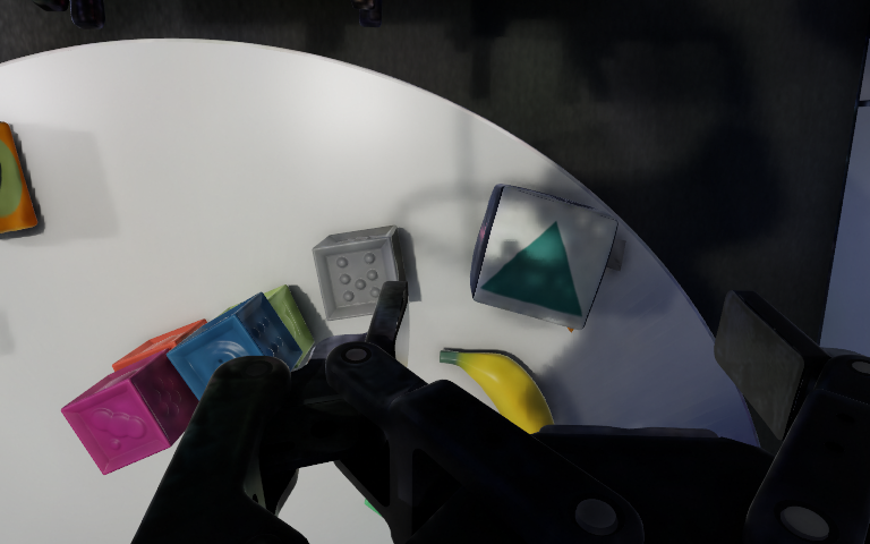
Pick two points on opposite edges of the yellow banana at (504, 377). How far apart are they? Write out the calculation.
Actual size ≈ 3.4 cm
Edges: (489, 396), (517, 363)
Size in the image = √((517 − 489)² + (396 − 363)²) = 43 px
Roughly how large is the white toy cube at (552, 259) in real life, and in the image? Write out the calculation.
Actual size ≈ 8.8 cm
Edges: (477, 236), (603, 276)
Size in the image = √((603 − 477)² + (276 − 236)²) = 132 px
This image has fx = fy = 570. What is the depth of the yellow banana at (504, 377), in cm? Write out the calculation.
Distance = focal length × actual size / size in the image = 570 × 3.4 / 43 = 45.1 cm
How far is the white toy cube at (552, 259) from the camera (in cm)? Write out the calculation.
Distance = focal length × actual size / size in the image = 570 × 8.8 / 132 = 38.0 cm
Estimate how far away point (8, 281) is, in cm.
46.4
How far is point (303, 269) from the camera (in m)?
0.454
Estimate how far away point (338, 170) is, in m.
0.435
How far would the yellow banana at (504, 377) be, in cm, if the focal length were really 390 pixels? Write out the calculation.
Distance = focal length × actual size / size in the image = 390 × 3.4 / 43 = 30.8 cm
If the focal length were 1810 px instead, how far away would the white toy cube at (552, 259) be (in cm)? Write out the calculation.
Distance = focal length × actual size / size in the image = 1810 × 8.8 / 132 = 120.7 cm
